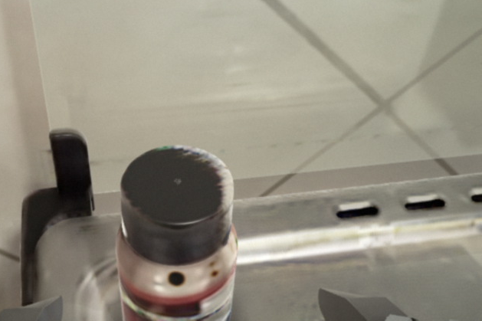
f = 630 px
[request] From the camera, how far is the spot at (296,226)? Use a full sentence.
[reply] The estimated depth of the spot at (296,226) from the camera is 34.8 centimeters.
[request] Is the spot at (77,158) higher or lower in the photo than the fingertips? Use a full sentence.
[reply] In the photo, the spot at (77,158) appears higher than the fingertips.
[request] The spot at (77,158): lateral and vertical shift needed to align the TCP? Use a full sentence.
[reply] Aligning the claw with the spot at (77,158) in the gripper's own frame takes 5.8 centimeters left and 3.4 centimeters up.
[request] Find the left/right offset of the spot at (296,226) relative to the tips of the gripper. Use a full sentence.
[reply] The left-right offset of the spot at (296,226) with respect to the end effector is 6.4 centimeters right.
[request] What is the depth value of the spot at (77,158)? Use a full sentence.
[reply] The camera sees the spot at (77,158) at a depth of 36.2 centimeters.
